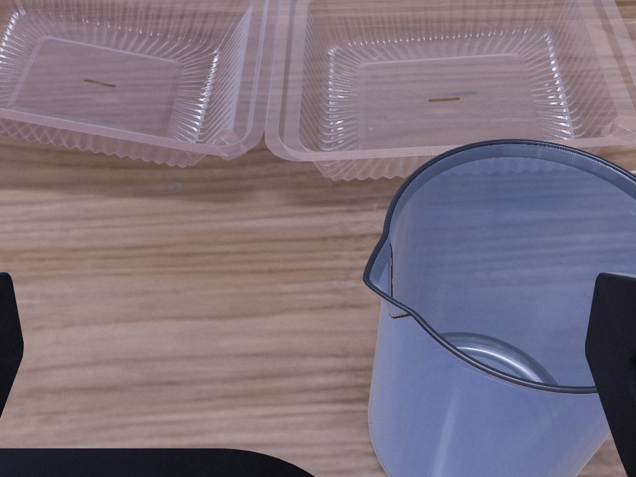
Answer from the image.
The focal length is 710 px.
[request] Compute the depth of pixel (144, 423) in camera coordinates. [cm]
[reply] approximately 23.5cm
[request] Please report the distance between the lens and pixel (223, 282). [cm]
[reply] approximately 27.2cm
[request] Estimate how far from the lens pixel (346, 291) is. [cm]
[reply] approximately 27.0cm
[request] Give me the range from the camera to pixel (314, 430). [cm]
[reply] approximately 23.4cm
